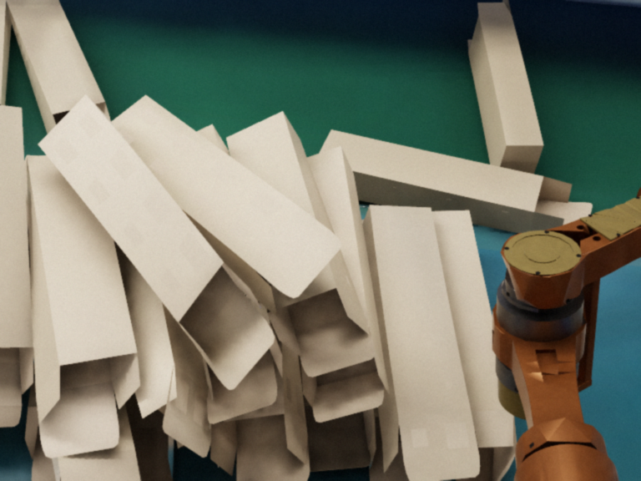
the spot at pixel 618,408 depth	109.3 centimetres
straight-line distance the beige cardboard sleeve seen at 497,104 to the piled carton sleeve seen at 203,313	53.0 centimetres
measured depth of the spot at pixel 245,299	93.8 centimetres
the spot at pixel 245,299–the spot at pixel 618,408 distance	41.2 centimetres
